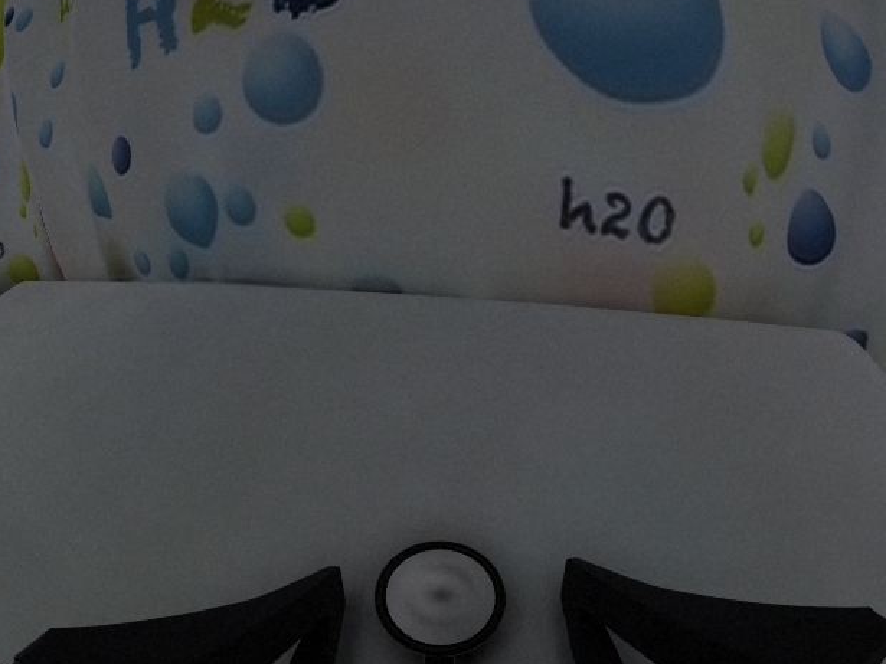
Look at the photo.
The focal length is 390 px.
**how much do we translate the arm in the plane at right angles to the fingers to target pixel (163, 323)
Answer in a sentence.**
Relative to where the gripper currently aims, pixel (163, 323) lies 20.2 cm left and 6.6 cm up.

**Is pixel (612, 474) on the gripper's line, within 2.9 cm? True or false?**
false

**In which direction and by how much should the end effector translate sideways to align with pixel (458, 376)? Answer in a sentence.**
Laterally, pixel (458, 376) lies away from the gripper tips by 0.4 cm right.

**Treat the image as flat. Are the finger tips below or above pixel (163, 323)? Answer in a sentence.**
In the image, the finger tips are below pixel (163, 323).

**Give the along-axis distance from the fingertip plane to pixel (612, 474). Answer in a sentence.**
Counting only the direction the gripper points, pixel (612, 474) is ahead of the jaw tips by 5.0 cm.

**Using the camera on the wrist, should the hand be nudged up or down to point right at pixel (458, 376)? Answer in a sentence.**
In the wrist camera frame, the gripper points at pixel (458, 376) by going up.

